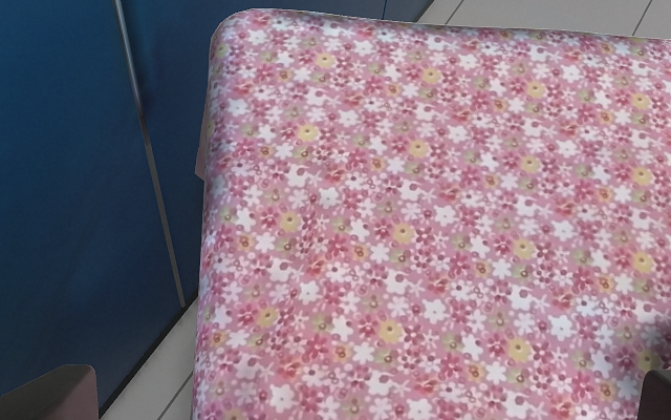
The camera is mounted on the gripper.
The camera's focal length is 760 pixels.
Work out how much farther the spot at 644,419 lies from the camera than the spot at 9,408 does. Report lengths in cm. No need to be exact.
about 2 centimetres
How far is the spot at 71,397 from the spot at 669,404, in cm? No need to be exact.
about 8 centimetres
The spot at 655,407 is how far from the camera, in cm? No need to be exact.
about 10 centimetres
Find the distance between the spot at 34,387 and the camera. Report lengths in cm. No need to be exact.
about 9 centimetres
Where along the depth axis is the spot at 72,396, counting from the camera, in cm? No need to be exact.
about 9 centimetres
